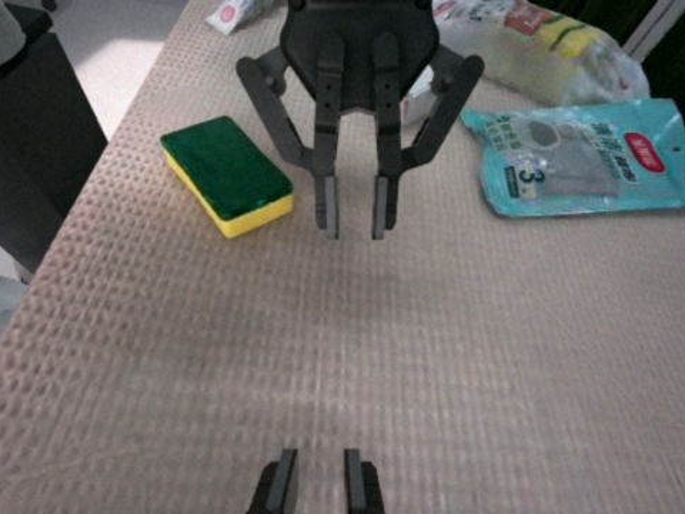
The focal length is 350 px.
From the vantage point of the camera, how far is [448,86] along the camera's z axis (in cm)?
18.6

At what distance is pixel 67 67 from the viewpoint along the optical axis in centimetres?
42.2

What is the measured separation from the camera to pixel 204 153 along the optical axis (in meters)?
0.288

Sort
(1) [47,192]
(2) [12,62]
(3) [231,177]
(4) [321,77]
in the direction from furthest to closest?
1. (1) [47,192]
2. (2) [12,62]
3. (3) [231,177]
4. (4) [321,77]

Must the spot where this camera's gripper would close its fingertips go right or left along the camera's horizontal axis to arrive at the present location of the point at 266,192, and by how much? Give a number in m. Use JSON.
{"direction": "left", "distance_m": 0.051}

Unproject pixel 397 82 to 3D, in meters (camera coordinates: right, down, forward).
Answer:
(0.028, -0.090, 0.180)

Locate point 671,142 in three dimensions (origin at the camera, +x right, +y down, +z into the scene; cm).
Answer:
(39.7, -13.9, 42.9)

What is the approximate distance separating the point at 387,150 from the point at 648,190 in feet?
1.175

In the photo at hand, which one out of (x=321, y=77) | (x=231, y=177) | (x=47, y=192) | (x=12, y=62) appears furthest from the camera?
(x=47, y=192)

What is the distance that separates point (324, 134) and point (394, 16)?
0.067 metres

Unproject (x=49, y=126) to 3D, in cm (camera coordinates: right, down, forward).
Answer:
(-34.3, -15.3, 40.8)

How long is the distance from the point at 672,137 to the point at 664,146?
21mm

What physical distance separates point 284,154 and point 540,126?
33.1cm

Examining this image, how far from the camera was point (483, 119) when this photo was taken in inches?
16.18

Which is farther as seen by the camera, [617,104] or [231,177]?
[617,104]

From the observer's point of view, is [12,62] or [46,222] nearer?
[12,62]

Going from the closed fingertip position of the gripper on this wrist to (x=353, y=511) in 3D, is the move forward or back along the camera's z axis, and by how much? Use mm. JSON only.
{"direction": "back", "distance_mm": 30}

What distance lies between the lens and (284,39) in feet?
0.600

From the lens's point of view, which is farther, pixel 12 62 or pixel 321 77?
pixel 12 62

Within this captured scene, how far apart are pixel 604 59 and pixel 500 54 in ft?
0.410

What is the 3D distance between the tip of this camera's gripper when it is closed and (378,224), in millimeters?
131

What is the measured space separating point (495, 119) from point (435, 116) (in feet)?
0.871

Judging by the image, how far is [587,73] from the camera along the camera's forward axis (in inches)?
17.52

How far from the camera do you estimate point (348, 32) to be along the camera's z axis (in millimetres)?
180

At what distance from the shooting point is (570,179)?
35.7cm

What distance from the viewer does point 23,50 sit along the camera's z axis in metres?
0.371

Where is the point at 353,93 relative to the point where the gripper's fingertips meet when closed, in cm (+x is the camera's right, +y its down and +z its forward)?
(1.5, -18.5, 3.3)
